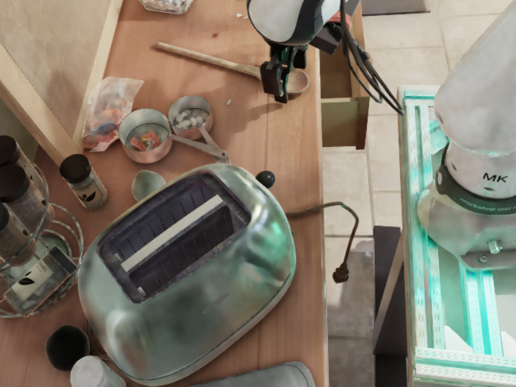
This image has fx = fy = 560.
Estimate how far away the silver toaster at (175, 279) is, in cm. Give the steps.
True size ≈ 24.7 cm
Endpoints: (96, 336), (280, 207)
Apparent size = √((280 − 96)² + (336 − 207)²) = 225 px
Distance = focal length × true size / apparent size = 560 × 24.7 / 225 = 61.5 cm
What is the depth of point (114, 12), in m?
1.100
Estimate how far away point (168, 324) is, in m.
0.597
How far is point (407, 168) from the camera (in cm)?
95.1
